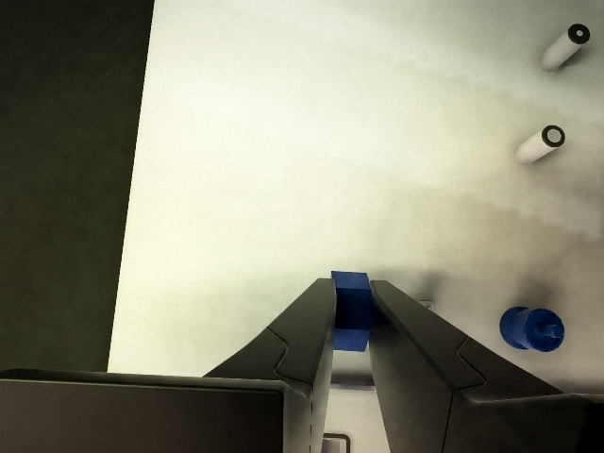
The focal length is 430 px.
Find the distance between the small blue plug at (532,328) and the camera. Report lengths in centimetres. Number only.
13.6
i need the depth for point (503,134)
Report lengths in centimetres. Number only.
16.1
the depth at point (228,192)? Report lengths in centimetres. Number only.
15.4
What's the camera depth reading for point (226,300)? Report lengths in centimetres. Number only.
14.8
What's the depth to point (198,123)? Report lengths in centimetres. Number only.
15.9
